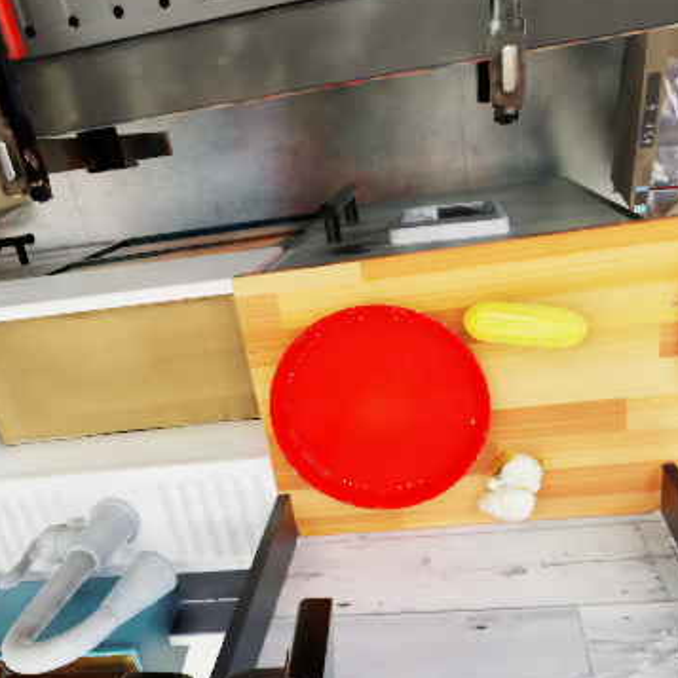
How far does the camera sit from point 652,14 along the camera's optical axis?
38.3 cm

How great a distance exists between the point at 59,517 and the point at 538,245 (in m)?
0.504

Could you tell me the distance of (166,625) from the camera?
579mm

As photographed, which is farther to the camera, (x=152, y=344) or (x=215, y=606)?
(x=152, y=344)

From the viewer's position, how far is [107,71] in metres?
0.425

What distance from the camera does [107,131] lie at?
0.509m

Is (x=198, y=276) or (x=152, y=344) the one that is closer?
(x=198, y=276)

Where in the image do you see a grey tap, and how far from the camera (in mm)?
(29, 659), 452 mm

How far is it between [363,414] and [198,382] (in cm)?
20.6

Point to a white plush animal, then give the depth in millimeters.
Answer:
(519, 498), 572 millimeters

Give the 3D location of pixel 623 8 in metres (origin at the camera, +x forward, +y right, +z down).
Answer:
(0.384, 0.143, -0.160)

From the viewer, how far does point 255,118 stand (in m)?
1.106

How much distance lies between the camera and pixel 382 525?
63.3 centimetres

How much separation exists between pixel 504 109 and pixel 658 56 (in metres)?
0.410

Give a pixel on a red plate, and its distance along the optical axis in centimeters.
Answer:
[356,414], 60.1 centimeters

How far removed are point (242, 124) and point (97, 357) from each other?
518mm

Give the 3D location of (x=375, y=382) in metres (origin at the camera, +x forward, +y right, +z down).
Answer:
(0.591, 0.030, 0.040)

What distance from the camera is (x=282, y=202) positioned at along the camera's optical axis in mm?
1135

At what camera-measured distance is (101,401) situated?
2.426 ft
